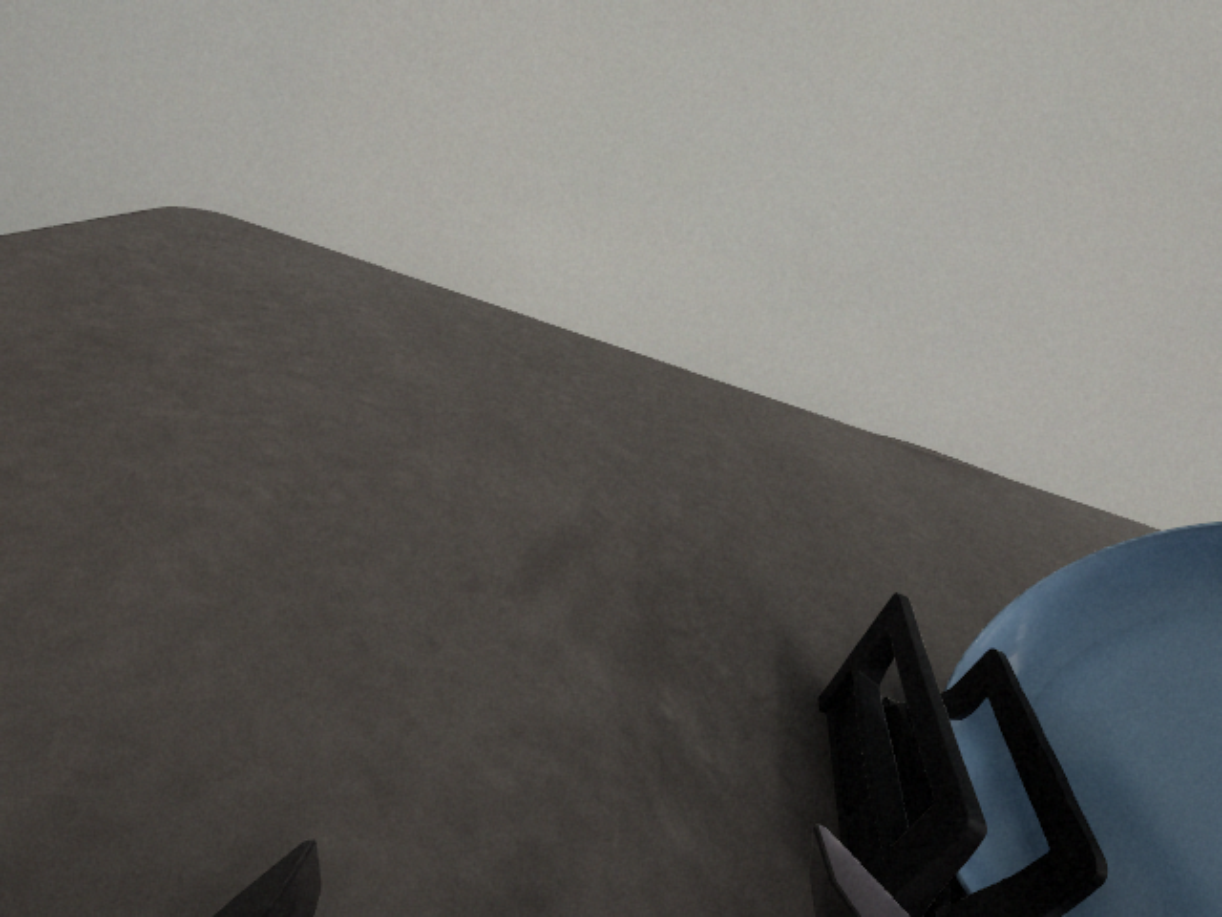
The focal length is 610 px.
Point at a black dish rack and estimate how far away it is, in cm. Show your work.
Position in the image: (881, 810)
Edges: (838, 824), (1040, 723)
Size in the image = √((1040 − 838)² + (824 − 723)²) = 226 px
Real size ≈ 9.1 cm
Distance = focal length × real size ÷ size in the image = 610 × 9.1 ÷ 226 = 24.6 cm
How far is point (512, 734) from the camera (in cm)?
25.0
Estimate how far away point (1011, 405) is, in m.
0.777
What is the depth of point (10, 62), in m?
0.611
